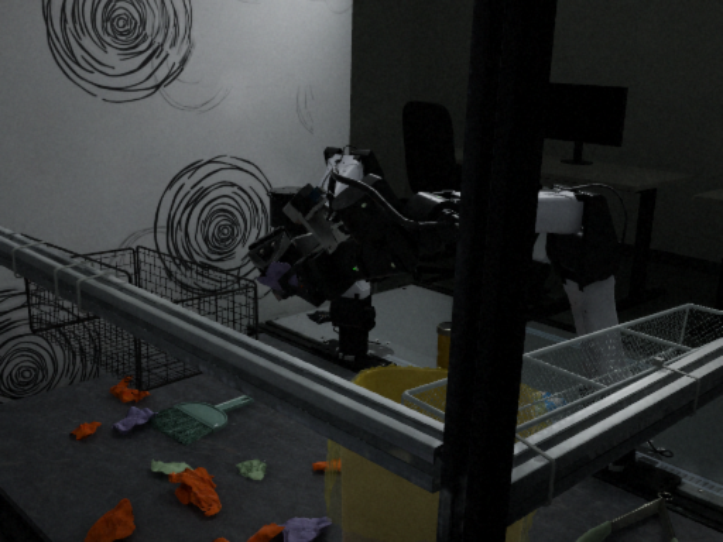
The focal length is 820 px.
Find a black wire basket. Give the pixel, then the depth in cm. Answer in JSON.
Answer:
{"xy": [38, 330], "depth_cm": 97.0}

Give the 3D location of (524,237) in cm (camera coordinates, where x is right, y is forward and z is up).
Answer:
(8.5, 42.8, 1.7)

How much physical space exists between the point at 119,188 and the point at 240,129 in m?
0.311

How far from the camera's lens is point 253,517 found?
1149 millimetres

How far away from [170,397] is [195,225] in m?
0.409

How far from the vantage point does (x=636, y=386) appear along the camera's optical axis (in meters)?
0.626

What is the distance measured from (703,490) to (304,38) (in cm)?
124.2

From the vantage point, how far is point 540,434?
543mm

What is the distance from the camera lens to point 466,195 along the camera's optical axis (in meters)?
0.426

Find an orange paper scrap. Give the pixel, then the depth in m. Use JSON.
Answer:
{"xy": [110, 522], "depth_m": 1.094}

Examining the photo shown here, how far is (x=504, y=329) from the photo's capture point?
43.4 cm

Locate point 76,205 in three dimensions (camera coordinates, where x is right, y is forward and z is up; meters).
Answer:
(-0.545, 1.568, 0.126)

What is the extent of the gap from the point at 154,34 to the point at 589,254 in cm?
97.0

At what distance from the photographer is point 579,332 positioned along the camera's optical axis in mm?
1221

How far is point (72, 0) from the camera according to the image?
1483 mm

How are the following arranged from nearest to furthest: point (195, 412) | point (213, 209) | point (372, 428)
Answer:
point (372, 428) → point (195, 412) → point (213, 209)

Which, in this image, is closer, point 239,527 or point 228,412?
point 239,527

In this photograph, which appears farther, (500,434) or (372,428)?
(372,428)

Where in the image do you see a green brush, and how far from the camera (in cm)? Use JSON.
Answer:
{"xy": [185, 418], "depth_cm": 142.5}

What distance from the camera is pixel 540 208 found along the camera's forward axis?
1.103 metres
